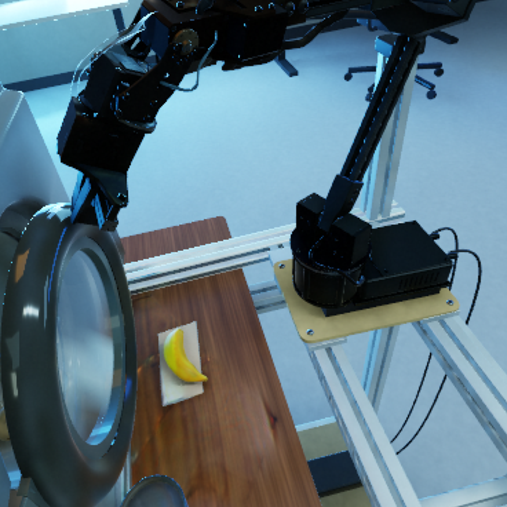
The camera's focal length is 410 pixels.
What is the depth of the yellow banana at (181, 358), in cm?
57.2
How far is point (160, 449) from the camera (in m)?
0.50
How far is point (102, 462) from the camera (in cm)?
33.2
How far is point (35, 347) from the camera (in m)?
0.26
